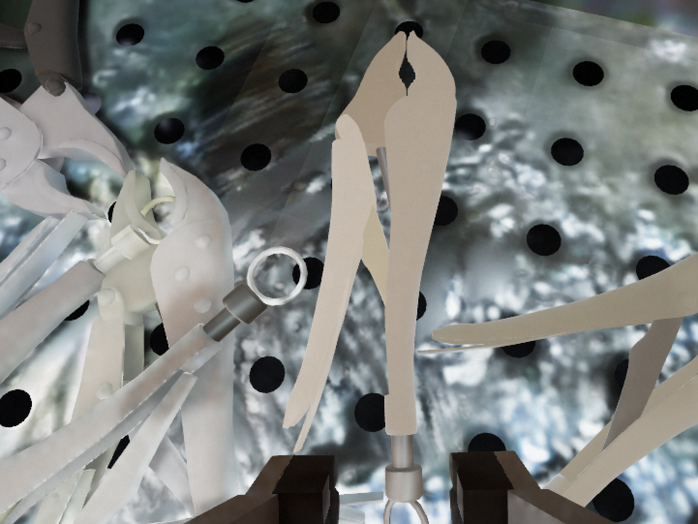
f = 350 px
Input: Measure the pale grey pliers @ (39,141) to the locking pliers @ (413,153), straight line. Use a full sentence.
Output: Going straight from the pale grey pliers @ (39,141) to the locking pliers @ (413,153) covers 7.2 inches.
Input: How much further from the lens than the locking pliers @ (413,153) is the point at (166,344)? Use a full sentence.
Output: The offset in depth of the point at (166,344) relative to the locking pliers @ (413,153) is 2.4 inches.
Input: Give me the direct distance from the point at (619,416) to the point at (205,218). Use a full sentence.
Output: Measured in 3D, the distance from the point at (619,416) to the point at (205,218) is 7.7 inches.
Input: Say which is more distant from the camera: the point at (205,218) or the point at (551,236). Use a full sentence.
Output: Comparing the point at (205,218) with the point at (551,236), the object at greater depth is the point at (551,236).
